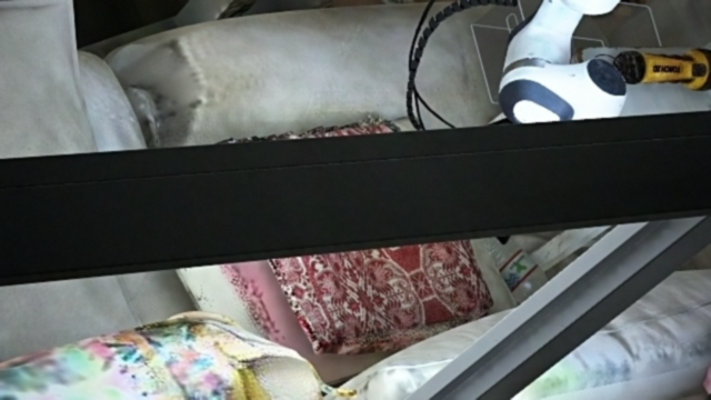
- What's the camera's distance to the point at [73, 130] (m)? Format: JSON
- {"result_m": 3.84}
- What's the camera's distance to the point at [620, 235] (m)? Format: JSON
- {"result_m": 2.28}
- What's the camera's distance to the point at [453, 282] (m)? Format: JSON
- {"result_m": 4.10}
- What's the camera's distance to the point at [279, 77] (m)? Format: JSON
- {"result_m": 4.17}
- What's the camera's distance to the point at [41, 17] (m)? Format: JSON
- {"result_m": 3.90}
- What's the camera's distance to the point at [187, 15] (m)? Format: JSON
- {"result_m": 4.56}
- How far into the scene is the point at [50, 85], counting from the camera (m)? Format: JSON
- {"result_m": 3.83}
